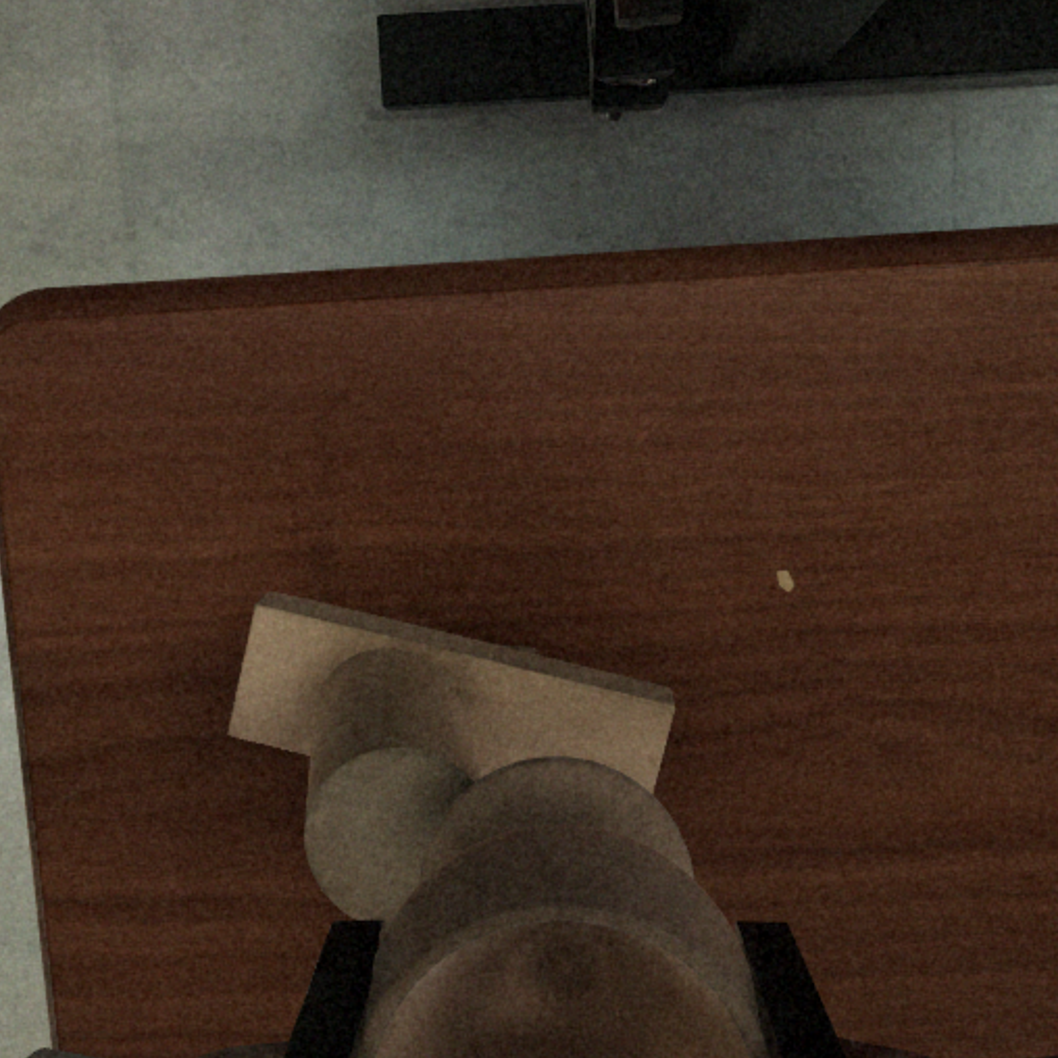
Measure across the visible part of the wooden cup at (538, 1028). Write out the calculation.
True span ~ 4.3 cm
Opposite edges: (362, 1028), (761, 1028)
Apparent span = 761 - 362 = 399 px
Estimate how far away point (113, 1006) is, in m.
0.327
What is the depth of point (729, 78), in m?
0.988
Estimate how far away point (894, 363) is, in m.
0.303
